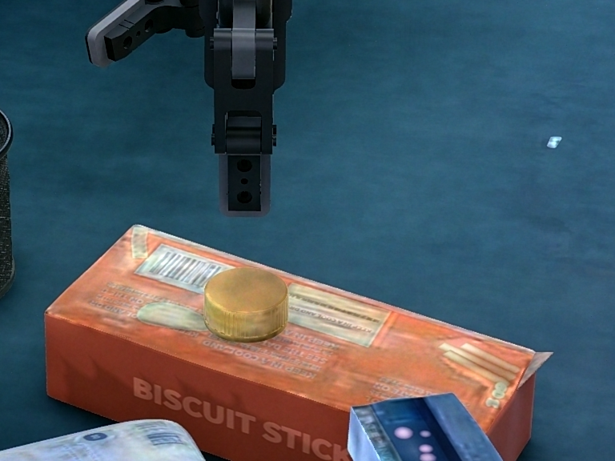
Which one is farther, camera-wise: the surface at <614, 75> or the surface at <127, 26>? The surface at <614, 75>
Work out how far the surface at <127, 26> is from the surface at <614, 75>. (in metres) 0.37 meters
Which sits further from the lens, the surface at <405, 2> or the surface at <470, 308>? The surface at <405, 2>
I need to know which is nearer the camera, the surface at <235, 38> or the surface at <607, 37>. The surface at <235, 38>
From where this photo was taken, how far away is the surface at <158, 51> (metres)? 1.57 meters
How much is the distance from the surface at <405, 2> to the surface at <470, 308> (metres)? 0.33 meters
